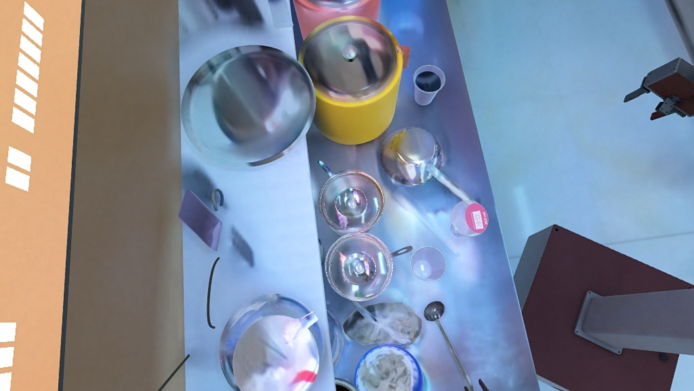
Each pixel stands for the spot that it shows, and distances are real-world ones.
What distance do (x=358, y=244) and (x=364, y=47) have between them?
51.1cm

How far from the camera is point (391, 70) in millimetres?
1084

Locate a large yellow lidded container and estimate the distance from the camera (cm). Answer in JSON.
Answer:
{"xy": [369, 113], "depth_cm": 111.0}

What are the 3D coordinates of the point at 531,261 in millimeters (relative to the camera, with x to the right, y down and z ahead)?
(779, 277, 1770)

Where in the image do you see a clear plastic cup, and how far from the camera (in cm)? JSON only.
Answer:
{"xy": [475, 215], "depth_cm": 111.7}

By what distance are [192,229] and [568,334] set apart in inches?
56.59

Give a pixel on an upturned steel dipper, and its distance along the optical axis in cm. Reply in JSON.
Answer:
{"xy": [410, 146], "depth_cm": 121.3}

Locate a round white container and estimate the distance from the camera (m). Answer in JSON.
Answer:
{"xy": [284, 361], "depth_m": 0.754}

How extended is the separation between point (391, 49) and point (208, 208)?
0.619 m

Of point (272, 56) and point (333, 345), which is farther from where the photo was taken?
point (272, 56)

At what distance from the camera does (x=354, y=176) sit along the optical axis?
3.759 ft

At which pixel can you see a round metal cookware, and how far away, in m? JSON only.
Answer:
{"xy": [273, 117], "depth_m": 1.021}

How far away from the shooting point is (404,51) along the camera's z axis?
1.086 metres

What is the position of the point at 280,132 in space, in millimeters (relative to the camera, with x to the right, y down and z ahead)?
(-161, -151, 1009)

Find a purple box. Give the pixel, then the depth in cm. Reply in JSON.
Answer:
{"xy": [197, 215], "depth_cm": 91.5}

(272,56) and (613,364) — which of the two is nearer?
(272,56)

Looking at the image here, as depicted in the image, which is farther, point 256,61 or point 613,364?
point 613,364

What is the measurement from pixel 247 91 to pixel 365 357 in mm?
742

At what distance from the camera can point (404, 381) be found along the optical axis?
107.0 cm

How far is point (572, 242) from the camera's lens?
1.688 metres

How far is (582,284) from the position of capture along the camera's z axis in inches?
64.64

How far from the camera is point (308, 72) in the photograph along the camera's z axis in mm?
1091

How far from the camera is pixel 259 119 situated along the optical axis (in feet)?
3.348
